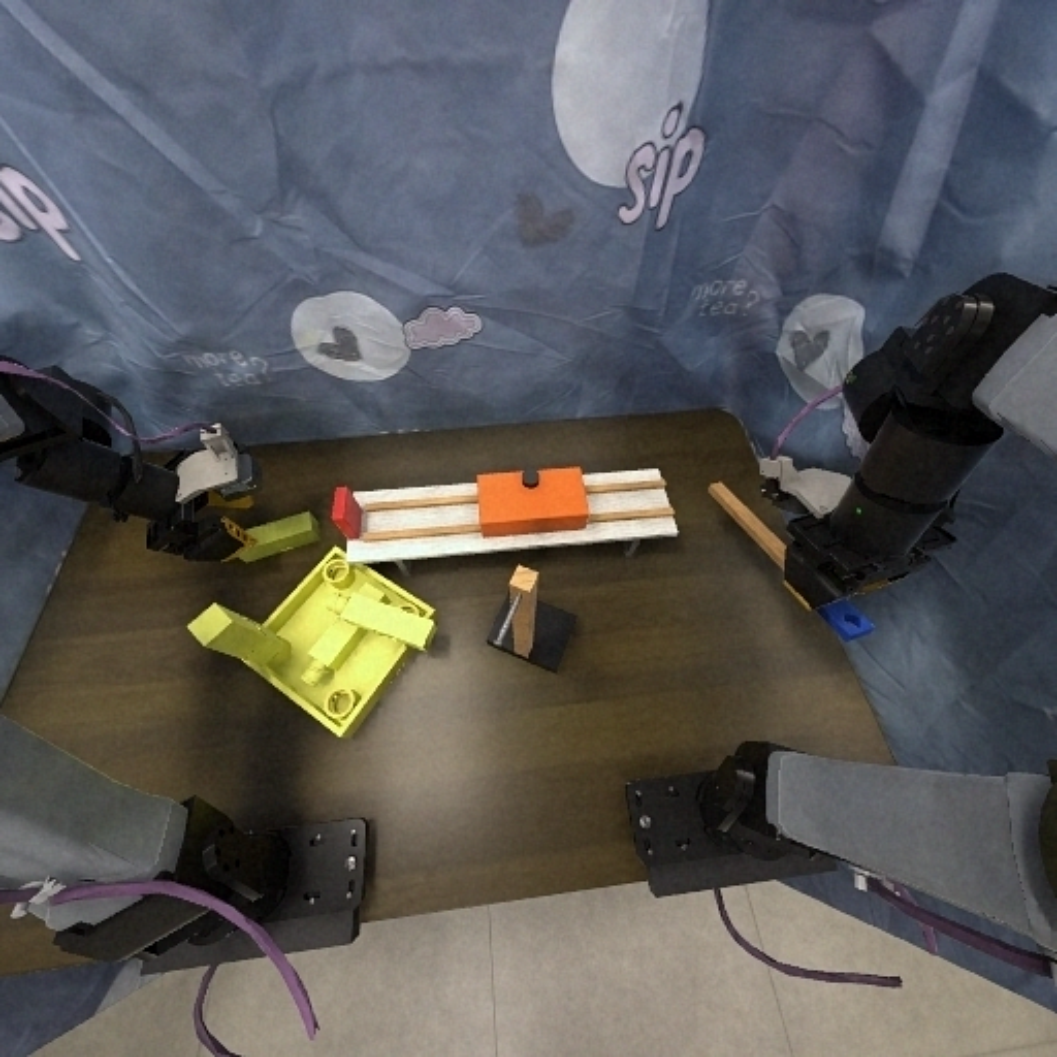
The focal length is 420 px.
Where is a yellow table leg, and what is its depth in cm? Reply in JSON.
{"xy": [387, 622], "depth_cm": 47.2}
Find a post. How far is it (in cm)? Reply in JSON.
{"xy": [519, 632], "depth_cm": 40.6}
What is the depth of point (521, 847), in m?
0.426
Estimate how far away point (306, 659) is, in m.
0.506
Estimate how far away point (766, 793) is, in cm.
31.0
